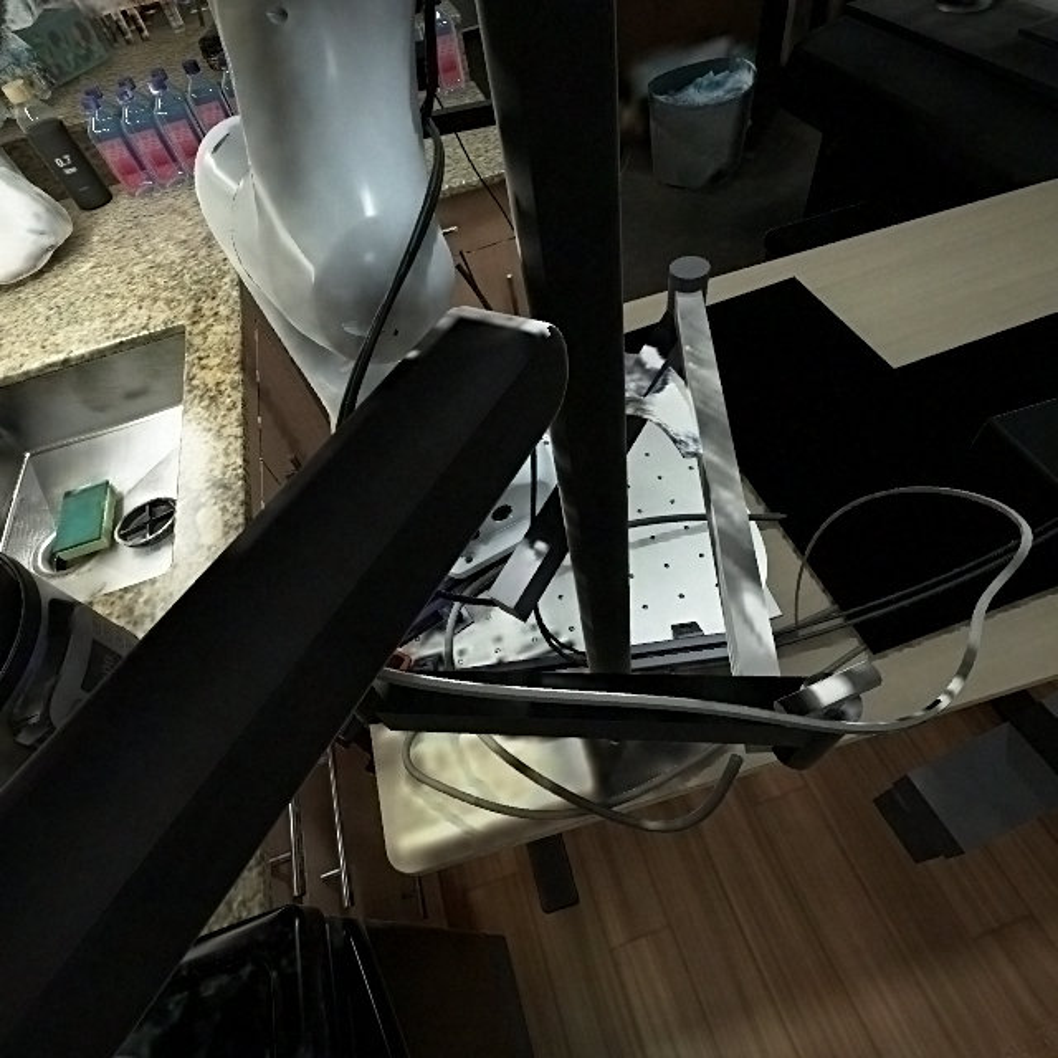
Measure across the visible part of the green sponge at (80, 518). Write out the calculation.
Real size ≈ 8.4 cm
Edge pixels: (59, 516), (112, 523)
Size in pixels = √((112 - 59)² + (523 - 516)²) = 53 px
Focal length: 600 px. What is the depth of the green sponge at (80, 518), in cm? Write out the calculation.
Depth = focal length · real size / size in pixels = 600 · 8.4 / 53 = 95.1 cm
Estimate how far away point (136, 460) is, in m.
1.054
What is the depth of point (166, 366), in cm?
105.3
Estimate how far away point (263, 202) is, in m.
0.337
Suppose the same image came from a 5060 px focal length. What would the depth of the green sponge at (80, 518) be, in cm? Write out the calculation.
Depth = focal length · real size / size in pixels = 5060 · 8.4 / 53 = 802.0 cm
